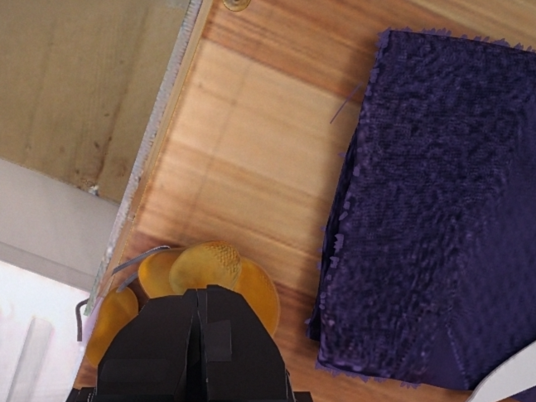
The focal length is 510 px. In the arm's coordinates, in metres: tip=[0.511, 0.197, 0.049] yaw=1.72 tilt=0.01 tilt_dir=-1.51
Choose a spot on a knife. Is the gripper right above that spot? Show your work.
Knife: pixel (509, 375)
Where the gripper would land: (203, 309)
Offset right in the image ≈ 0.097 m
Offset up in the image ≈ -0.031 m
Image right, in the arm's axes = (cos(yaw), sin(yaw)) = (cos(1.72), sin(1.72)) = (-0.149, 0.989)
Image up, in the arm's axes = (-sin(yaw), cos(yaw)) = (-0.989, -0.149)
Move = offset right × image right + offset up × image up = 0.097 × (-0.149, 0.989) + (-0.031) × (-0.989, -0.149) = (0.016, 0.101) m
New position = tip + move = (0.511, 0.197) + (0.016, 0.101) = (0.527, 0.298) m
Length of the move = √(0.016² + 0.101²) = 0.102 m
Lined up (within 0.02 m)? 0.102 ≥ 0.02, so no
